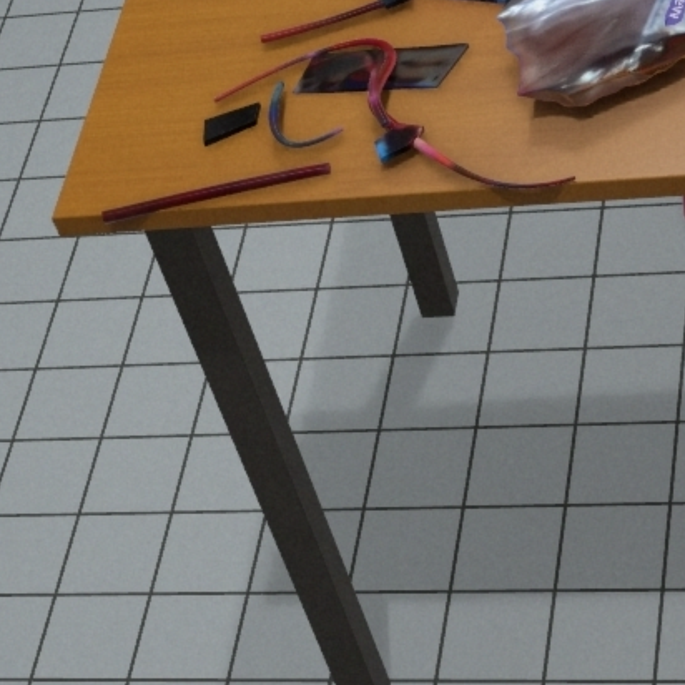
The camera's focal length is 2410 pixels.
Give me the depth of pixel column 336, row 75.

roughly 190 centimeters

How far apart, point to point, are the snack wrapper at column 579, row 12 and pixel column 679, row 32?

roughly 8 centimeters

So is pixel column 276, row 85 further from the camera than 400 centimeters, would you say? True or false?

false

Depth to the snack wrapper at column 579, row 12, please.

roughly 182 centimeters

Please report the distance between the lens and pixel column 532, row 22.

roughly 183 centimeters

